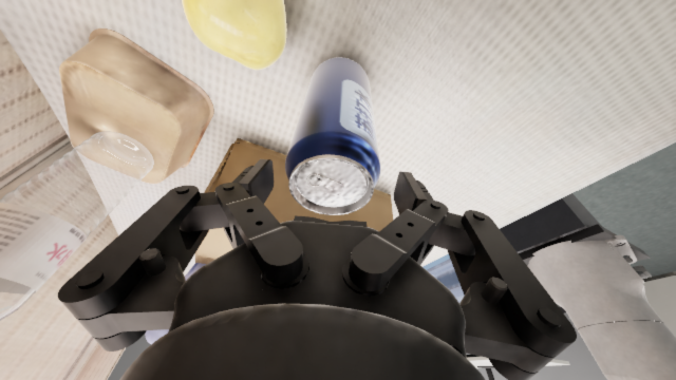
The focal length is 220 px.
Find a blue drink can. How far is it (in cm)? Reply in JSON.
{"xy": [344, 133], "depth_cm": 12.7}
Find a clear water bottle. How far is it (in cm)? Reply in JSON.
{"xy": [29, 246], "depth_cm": 16.1}
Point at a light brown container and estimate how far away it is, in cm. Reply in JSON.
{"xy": [126, 100], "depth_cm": 21.5}
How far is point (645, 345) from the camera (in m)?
0.335
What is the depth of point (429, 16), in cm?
19.5
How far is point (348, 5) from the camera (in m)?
0.192
